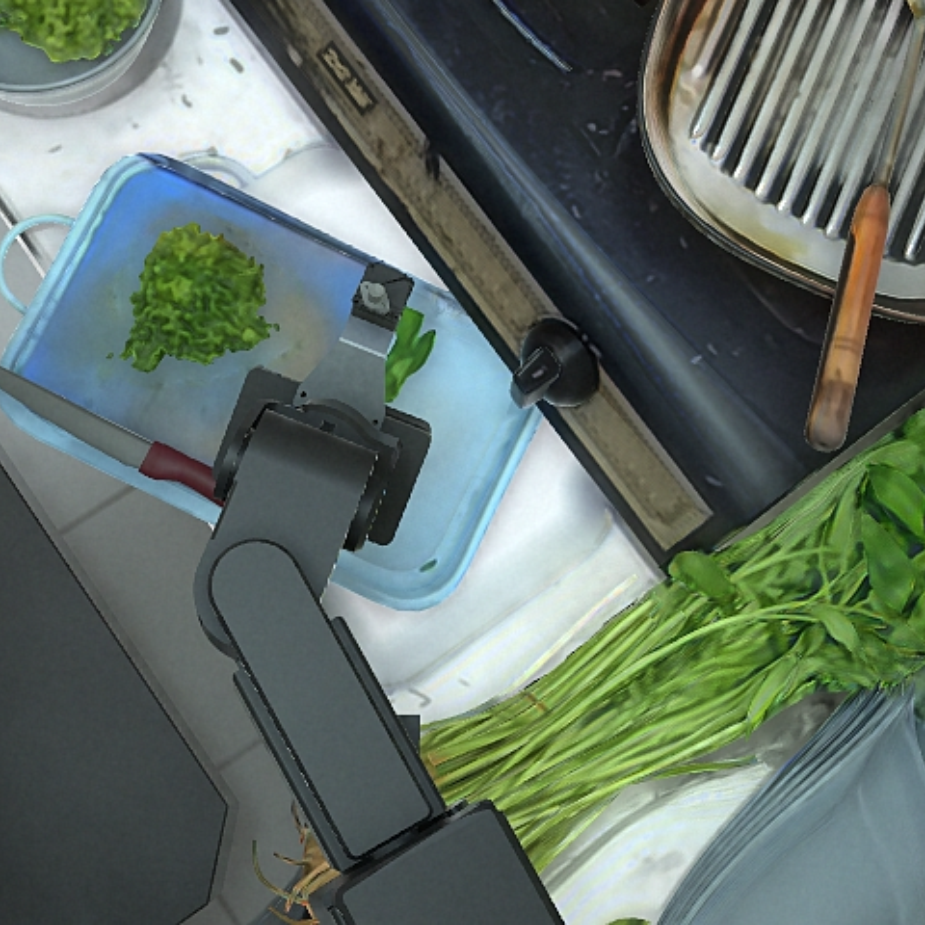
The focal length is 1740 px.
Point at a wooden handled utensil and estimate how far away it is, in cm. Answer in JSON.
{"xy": [868, 255], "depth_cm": 90.5}
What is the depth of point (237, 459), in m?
0.811
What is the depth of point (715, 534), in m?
0.987
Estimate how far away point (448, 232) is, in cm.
102.4
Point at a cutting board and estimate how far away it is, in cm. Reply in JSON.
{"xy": [164, 407], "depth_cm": 102.5}
